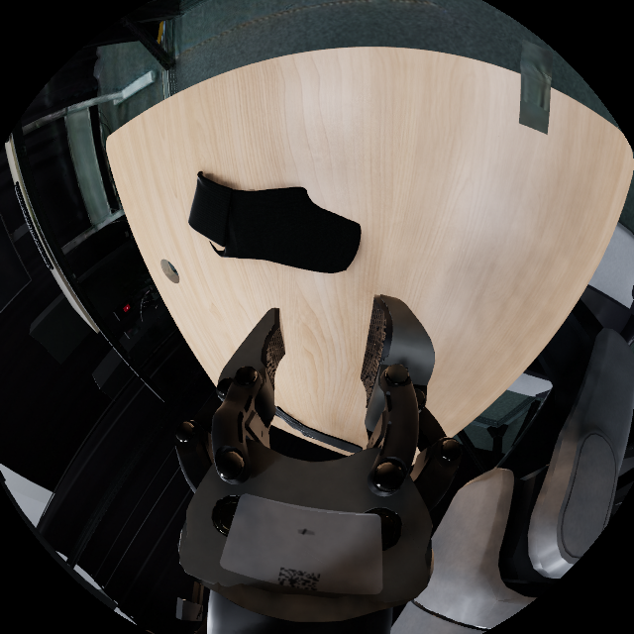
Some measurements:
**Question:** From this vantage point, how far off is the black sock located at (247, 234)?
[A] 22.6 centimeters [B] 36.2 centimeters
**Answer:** A

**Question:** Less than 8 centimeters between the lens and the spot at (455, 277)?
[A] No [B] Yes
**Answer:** A

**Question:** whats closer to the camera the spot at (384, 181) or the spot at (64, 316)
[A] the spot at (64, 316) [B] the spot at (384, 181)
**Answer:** B

